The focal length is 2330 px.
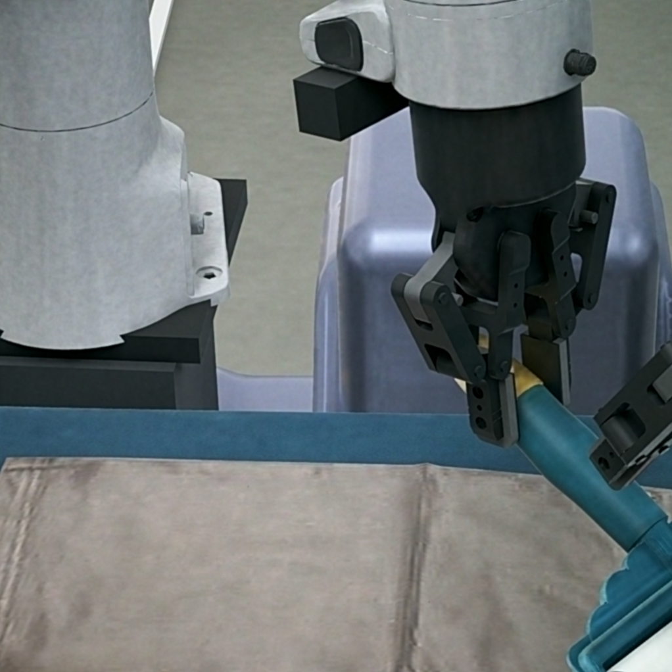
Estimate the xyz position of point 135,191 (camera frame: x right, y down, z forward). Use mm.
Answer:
(-120, -87, 1393)

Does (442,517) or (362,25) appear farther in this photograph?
(442,517)

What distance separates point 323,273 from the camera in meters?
1.620

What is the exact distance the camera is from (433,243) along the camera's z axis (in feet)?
3.335

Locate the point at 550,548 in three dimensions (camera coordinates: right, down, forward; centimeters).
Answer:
(11.5, 11.4, 124.7)

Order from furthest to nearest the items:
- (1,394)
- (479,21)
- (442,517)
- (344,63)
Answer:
(1,394) → (442,517) → (344,63) → (479,21)

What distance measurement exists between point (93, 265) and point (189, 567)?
23.7 cm

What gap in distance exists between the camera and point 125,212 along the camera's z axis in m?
1.394

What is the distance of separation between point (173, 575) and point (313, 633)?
91 mm

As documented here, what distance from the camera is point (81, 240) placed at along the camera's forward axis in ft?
4.557

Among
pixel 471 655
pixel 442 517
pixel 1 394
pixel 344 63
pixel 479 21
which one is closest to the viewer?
pixel 479 21

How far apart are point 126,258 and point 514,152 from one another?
46.6 centimetres

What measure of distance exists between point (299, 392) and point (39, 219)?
2.217 ft

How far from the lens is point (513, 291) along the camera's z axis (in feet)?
3.375

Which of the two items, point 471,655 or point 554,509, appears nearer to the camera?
point 471,655

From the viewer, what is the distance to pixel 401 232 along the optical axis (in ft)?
4.907

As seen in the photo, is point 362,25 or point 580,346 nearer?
point 362,25

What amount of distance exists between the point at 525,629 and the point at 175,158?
40.7cm

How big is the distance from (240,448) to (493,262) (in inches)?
13.94

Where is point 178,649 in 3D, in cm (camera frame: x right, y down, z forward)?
(-8.0, 15.9, 118.5)

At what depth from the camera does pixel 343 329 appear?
1535 mm

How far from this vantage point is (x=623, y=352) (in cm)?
151.9

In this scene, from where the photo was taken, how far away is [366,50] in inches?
39.64
